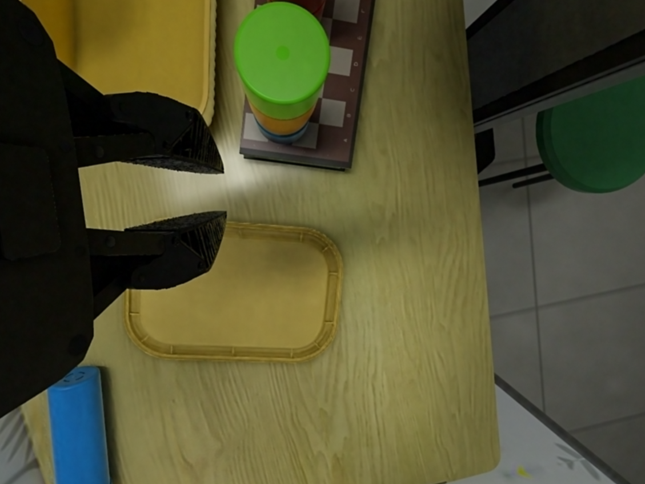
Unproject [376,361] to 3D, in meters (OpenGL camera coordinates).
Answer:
(0.071, -0.157, -0.408)

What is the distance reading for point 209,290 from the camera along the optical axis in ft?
1.180

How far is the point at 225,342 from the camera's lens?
1.218ft

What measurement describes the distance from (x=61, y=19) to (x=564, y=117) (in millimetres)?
893

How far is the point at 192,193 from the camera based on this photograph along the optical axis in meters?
0.348

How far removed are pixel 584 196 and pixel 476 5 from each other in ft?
2.733

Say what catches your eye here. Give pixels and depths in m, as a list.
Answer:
- green cylinder (284, 40): 0.168 m

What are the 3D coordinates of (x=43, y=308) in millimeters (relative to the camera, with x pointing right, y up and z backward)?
(-59, -14, -62)

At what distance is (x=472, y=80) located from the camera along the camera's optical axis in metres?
0.482

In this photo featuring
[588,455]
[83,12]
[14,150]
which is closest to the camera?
[14,150]

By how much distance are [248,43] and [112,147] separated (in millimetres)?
110

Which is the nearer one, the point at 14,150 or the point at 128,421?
the point at 14,150

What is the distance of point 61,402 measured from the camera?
314 mm

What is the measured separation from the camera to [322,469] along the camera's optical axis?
0.420 meters

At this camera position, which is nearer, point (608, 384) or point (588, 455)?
point (588, 455)

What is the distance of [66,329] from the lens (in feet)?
0.220

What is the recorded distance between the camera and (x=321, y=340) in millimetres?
393

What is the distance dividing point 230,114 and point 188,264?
25.9 cm
